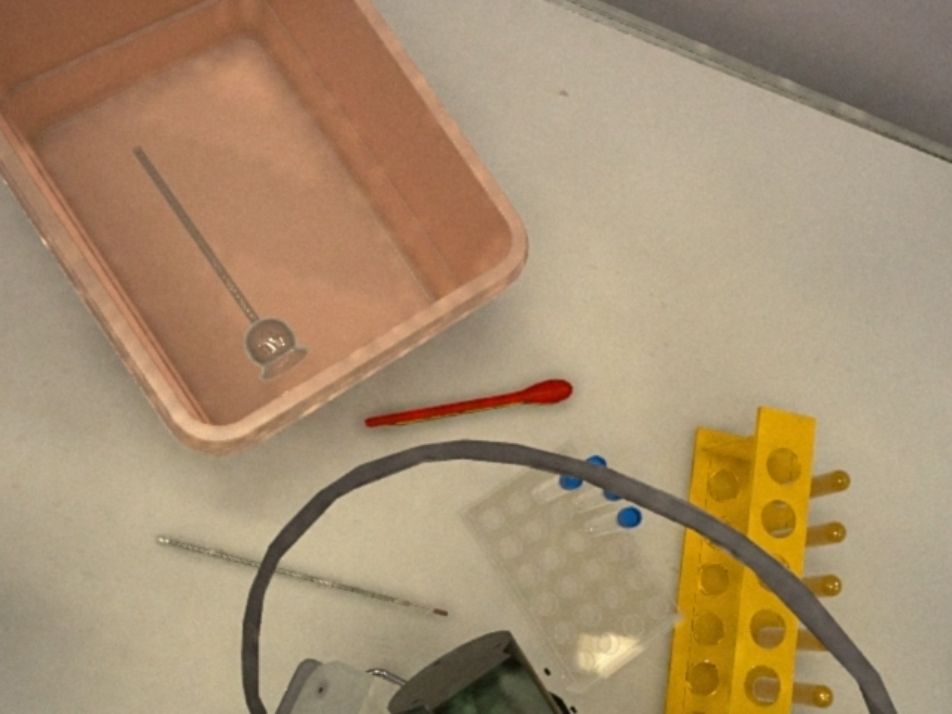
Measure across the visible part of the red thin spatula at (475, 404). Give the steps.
Actual size ≈ 14.1 cm
Edges: (364, 423), (572, 388)
Size in the image = √((572 − 364)² + (423 − 388)²) = 211 px
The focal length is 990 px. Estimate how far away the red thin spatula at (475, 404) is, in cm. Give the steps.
Distance from the camera = focal length × actual size ÷ size in the image = 990 × 14.1 ÷ 211 = 66.2 cm
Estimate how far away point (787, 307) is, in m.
0.725
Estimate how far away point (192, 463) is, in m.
0.606
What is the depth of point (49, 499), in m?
0.584
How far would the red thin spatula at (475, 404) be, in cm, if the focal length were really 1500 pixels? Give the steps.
Distance from the camera = focal length × actual size ÷ size in the image = 1500 × 14.1 ÷ 211 = 100.2 cm
